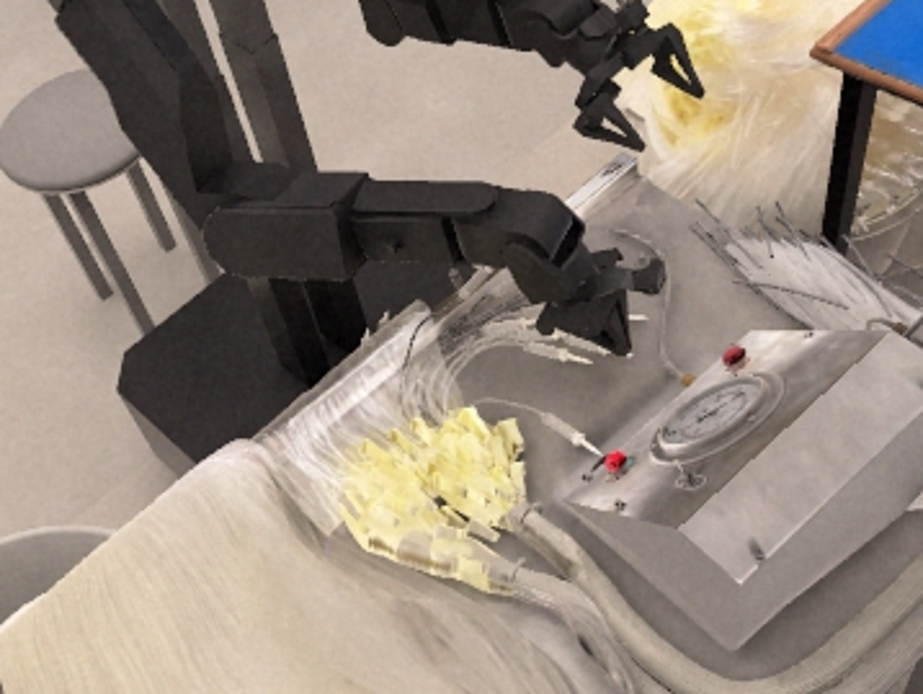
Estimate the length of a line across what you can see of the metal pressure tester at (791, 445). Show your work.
Physical size ≈ 21.5 cm
Edges: (714, 364), (876, 534)
Size in the image = √((876 - 714)² + (534 - 364)²) = 235 px
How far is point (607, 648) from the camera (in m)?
1.12
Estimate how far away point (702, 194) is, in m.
2.02
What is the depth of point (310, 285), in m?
2.04
